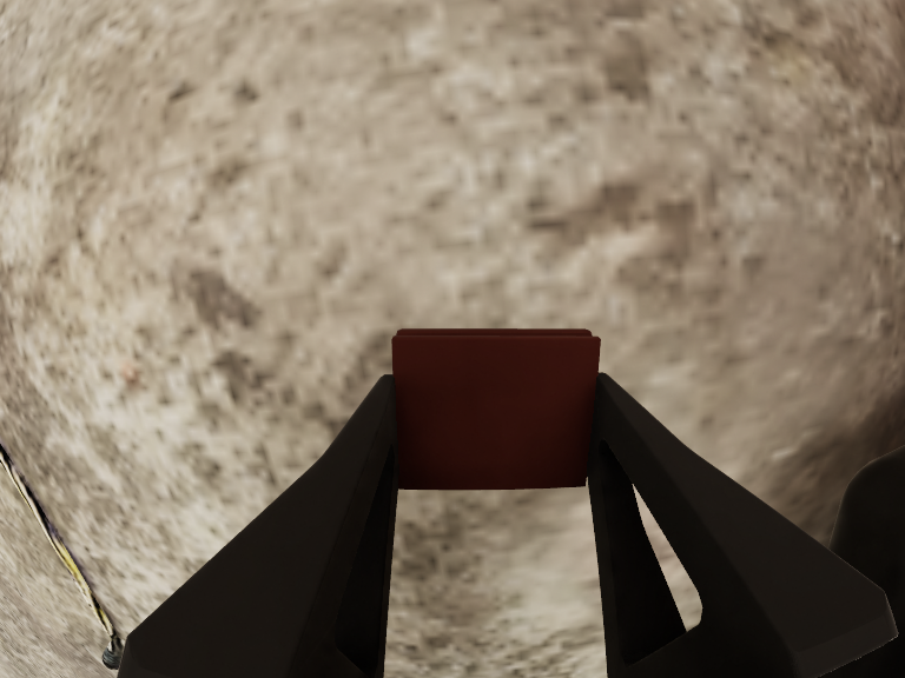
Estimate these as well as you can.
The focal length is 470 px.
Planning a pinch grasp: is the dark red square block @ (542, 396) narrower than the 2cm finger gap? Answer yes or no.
No.

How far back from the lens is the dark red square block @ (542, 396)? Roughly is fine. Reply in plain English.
The dark red square block @ (542, 396) lies at roughly 10cm from the camera.

